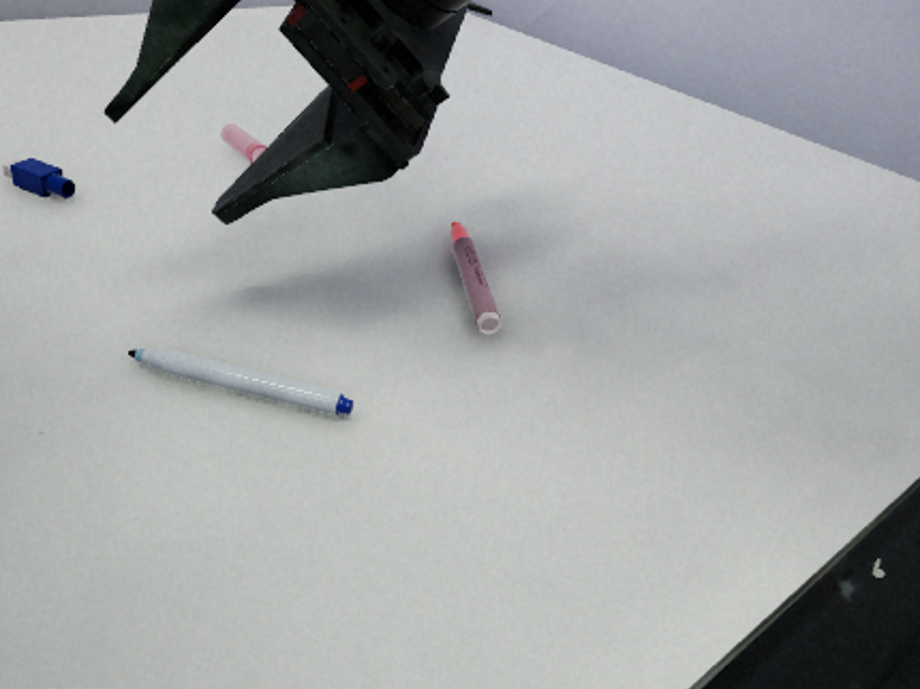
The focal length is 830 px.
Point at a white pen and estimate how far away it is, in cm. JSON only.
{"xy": [313, 394], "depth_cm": 30.6}
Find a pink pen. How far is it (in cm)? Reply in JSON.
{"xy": [465, 259], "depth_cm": 40.4}
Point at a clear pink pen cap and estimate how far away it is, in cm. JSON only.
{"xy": [244, 142], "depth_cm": 49.2}
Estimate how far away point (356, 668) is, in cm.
22.4
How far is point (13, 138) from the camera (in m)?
0.486
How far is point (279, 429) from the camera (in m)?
0.301
